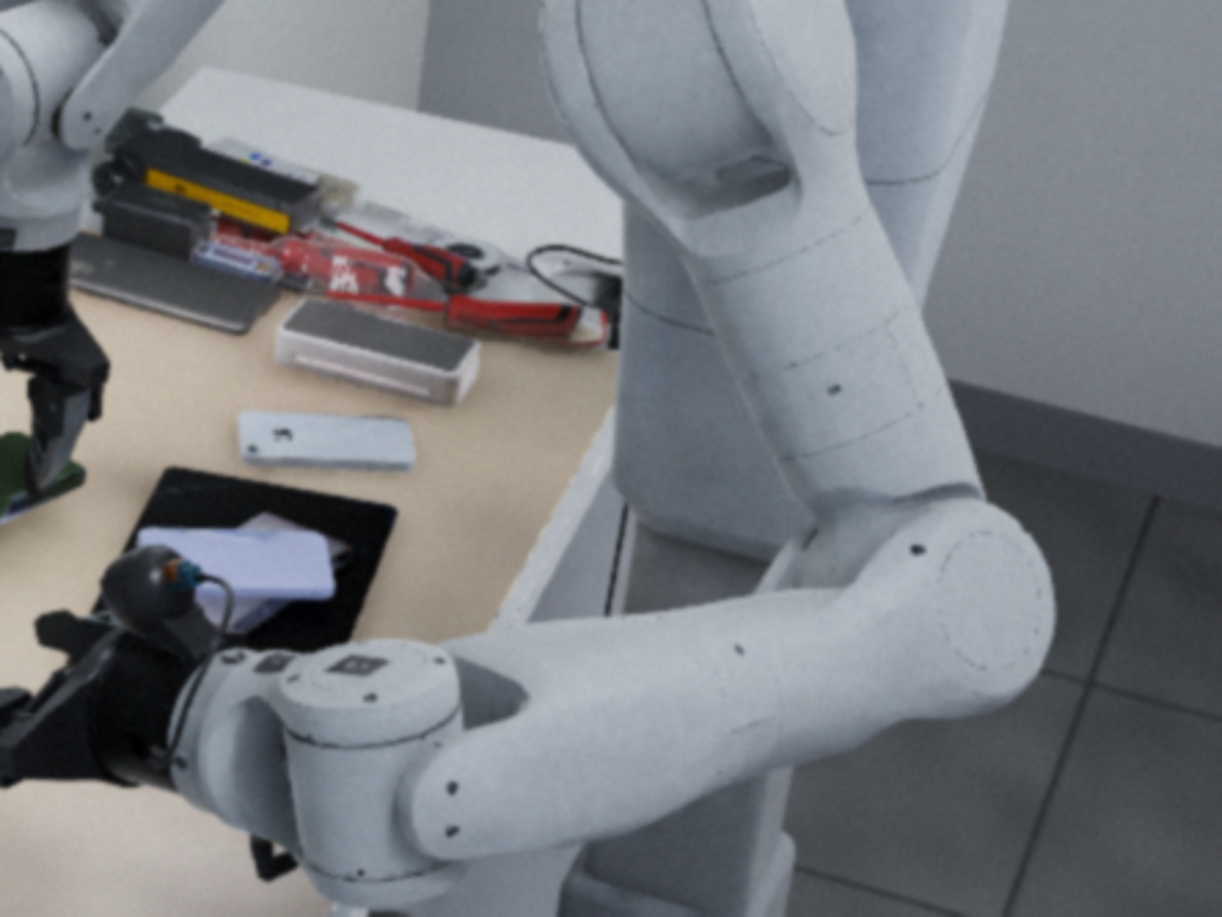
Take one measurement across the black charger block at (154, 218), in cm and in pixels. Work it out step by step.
Actual size ≈ 8.7 cm
Edges: (93, 202), (209, 233)
Apparent size = √((209 - 93)² + (233 - 202)²) = 120 px
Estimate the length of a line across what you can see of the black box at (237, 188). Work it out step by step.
Actual size ≈ 15.6 cm
Edges: (115, 148), (318, 215)
Apparent size = √((318 - 115)² + (215 - 148)²) = 214 px
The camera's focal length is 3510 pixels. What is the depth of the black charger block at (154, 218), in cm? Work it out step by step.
Distance from the camera = focal length × actual size / apparent size = 3510 × 8.7 / 120 = 254.5 cm
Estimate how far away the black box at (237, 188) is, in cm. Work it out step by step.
Distance from the camera = focal length × actual size / apparent size = 3510 × 15.6 / 214 = 255.9 cm
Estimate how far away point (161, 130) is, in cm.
261.3
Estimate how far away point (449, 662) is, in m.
1.499
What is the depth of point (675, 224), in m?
1.645
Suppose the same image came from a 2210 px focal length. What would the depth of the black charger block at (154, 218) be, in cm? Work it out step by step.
Distance from the camera = focal length × actual size / apparent size = 2210 × 8.7 / 120 = 160.2 cm
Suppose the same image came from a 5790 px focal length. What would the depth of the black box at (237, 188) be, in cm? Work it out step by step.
Distance from the camera = focal length × actual size / apparent size = 5790 × 15.6 / 214 = 422.1 cm
